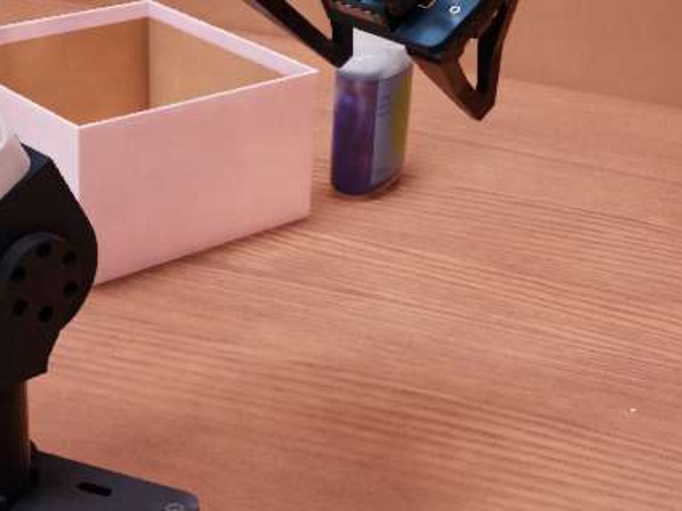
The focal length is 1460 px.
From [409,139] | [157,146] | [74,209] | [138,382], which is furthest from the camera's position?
[409,139]

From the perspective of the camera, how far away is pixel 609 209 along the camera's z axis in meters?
1.023

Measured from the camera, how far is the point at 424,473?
717 mm

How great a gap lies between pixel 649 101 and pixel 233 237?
0.456 m

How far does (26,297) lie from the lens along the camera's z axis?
553 millimetres

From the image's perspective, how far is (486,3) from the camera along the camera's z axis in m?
0.651

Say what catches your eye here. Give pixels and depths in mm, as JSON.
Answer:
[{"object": "purple bottle", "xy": [384, 122], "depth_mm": 996}]

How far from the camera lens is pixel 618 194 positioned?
105.0cm

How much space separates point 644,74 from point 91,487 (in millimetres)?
747

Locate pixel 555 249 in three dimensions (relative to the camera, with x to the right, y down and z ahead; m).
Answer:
(0.141, -0.004, 0.958)

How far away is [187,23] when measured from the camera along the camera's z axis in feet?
3.354

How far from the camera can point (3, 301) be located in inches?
21.48

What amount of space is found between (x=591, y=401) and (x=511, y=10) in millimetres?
229

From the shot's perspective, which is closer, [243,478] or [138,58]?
[243,478]

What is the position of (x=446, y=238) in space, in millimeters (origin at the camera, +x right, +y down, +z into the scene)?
(70, -11, 964)

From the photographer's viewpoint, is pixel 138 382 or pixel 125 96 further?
pixel 125 96

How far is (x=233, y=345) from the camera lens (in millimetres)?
820

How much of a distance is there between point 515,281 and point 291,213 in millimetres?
158
